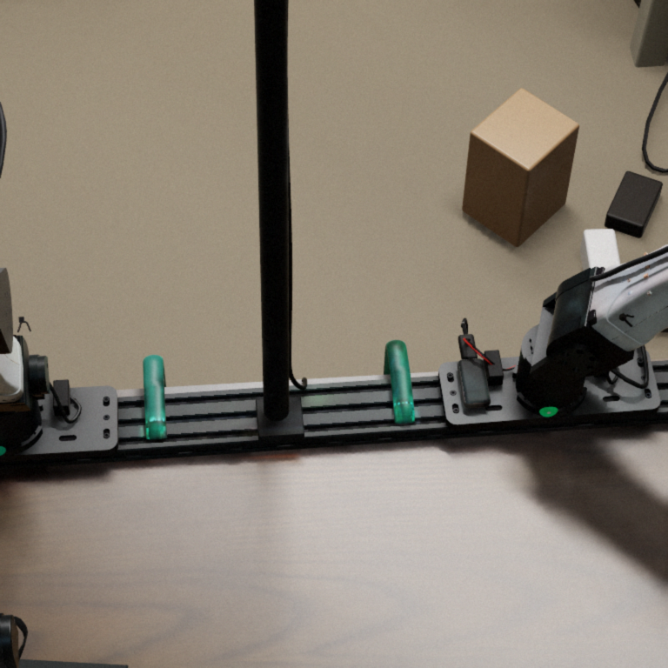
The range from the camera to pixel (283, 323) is 1.59 metres.
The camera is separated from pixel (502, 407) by 1.71 metres.
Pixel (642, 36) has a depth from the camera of 2.97 metres.
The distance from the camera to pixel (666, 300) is 1.55 metres.
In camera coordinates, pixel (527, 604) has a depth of 1.63 metres.
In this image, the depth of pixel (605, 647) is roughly 1.60 metres.
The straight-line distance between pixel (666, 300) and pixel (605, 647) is 0.31 metres.
